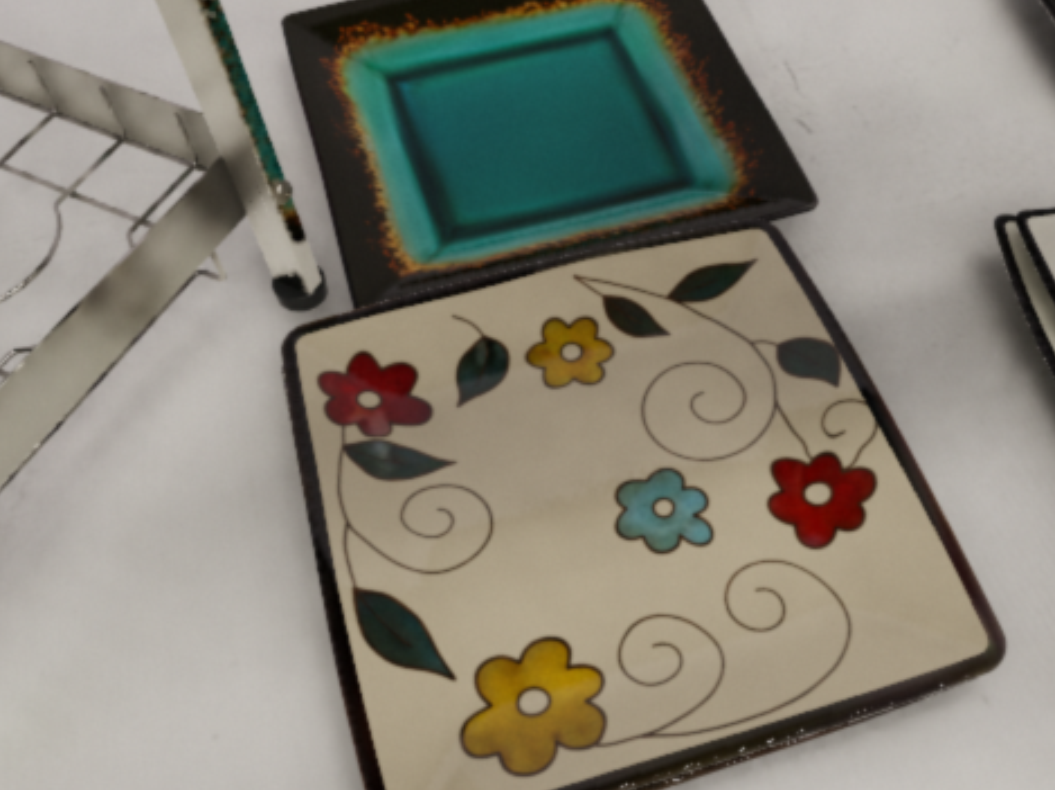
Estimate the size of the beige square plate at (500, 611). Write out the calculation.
True size ~ 21.6 cm
Edges: (321, 600), (901, 434)
Size in pixels = sqrt((901 - 321)**2 + (600 - 434)**2) = 603 px
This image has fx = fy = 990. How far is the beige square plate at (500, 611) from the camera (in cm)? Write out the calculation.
Distance = focal length * true size / size in pixels = 990 * 21.6 / 603 = 35.5 cm
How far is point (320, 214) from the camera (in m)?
0.469
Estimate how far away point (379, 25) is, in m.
0.504
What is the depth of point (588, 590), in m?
0.348
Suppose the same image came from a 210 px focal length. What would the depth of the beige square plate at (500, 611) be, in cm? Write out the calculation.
Distance = focal length * true size / size in pixels = 210 * 21.6 / 603 = 7.5 cm
